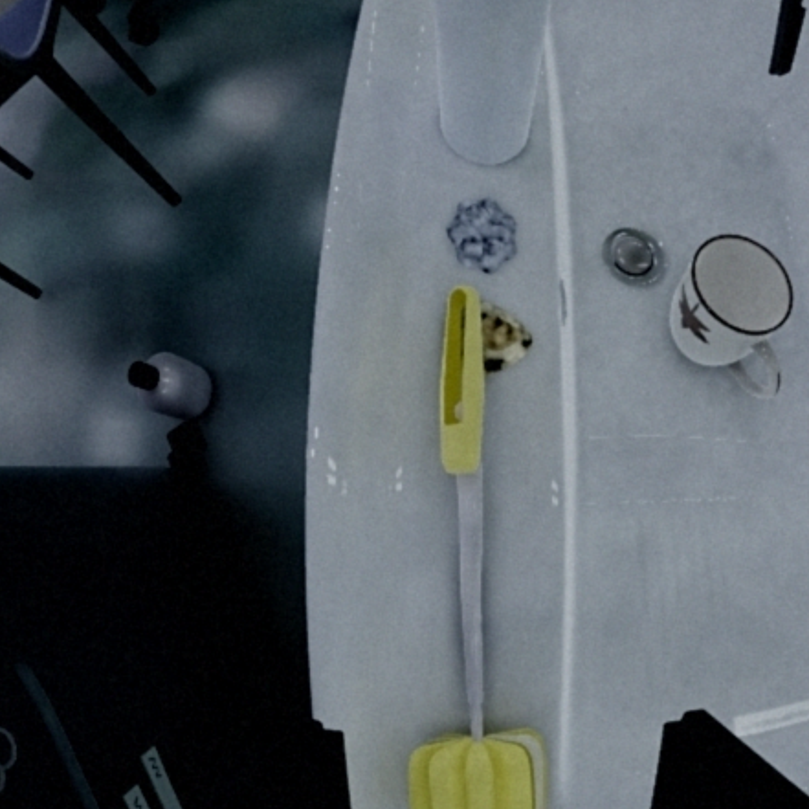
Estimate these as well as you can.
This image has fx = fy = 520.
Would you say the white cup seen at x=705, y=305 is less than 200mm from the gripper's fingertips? No
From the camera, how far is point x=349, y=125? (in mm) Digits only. 218
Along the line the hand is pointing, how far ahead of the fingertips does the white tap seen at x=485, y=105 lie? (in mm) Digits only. 125
